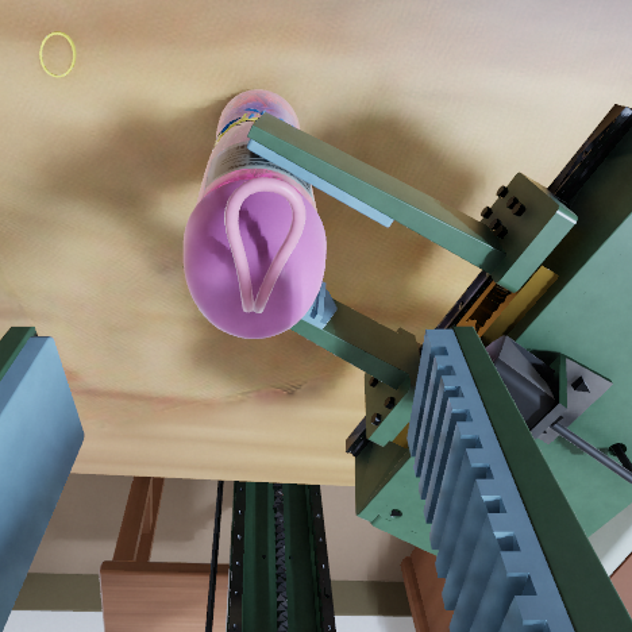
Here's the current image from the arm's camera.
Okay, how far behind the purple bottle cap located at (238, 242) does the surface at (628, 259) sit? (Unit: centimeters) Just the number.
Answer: 3.6
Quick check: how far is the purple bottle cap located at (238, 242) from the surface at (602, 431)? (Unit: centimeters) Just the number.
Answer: 13.0
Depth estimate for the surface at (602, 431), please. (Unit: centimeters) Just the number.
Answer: 16.6
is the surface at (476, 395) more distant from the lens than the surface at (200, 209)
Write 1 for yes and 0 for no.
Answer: 0
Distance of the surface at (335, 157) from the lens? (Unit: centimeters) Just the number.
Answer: 14.9
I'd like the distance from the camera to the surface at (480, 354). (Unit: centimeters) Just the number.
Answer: 7.5
